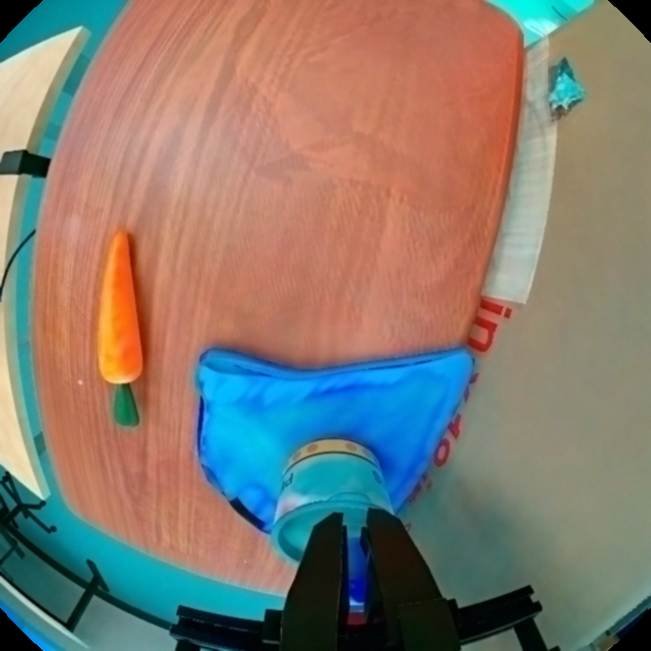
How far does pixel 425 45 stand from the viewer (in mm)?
123

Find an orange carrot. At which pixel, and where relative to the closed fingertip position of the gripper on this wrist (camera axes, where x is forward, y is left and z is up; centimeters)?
(117, 335), offset (5.7, 12.9, 6.6)

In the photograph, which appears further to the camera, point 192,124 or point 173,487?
point 173,487

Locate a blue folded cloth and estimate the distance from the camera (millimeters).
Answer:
(396, 423), 166 millimeters

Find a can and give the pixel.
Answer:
(339,471)

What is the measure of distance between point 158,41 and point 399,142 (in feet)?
0.630

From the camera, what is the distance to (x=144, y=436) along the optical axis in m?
0.183

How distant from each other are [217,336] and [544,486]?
0.602 ft

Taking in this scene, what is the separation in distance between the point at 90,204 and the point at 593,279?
0.285 m

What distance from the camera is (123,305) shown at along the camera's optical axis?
144 mm

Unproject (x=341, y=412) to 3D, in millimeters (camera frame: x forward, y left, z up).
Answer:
(164, -9, -50)

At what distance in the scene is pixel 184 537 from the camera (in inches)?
8.30

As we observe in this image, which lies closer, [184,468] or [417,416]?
[417,416]

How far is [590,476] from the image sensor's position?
0.221 feet

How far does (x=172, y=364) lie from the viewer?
0.170 metres

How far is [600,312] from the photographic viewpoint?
0.271 feet

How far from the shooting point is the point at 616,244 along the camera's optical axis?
0.076 m

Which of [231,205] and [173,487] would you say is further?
[173,487]

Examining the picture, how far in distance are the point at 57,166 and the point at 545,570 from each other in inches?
14.56

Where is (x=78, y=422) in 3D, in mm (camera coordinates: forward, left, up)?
(183, 212, -83)
